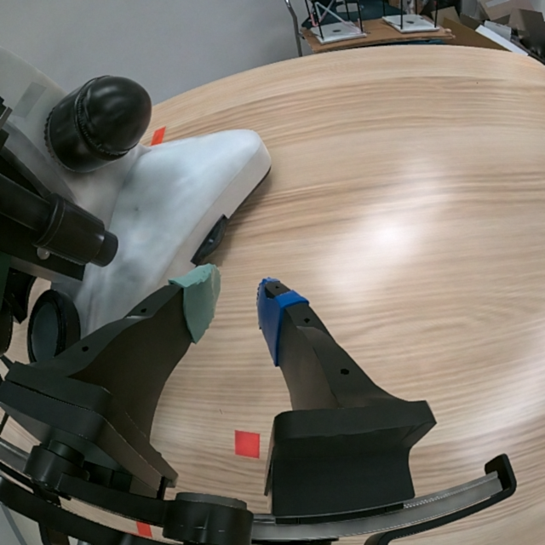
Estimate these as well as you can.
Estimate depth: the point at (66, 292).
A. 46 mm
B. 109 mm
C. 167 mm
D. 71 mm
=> C.
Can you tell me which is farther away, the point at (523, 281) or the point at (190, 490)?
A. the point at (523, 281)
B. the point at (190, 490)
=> B.
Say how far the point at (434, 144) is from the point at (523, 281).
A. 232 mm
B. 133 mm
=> B.
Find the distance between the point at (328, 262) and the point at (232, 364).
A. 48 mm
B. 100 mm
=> B.
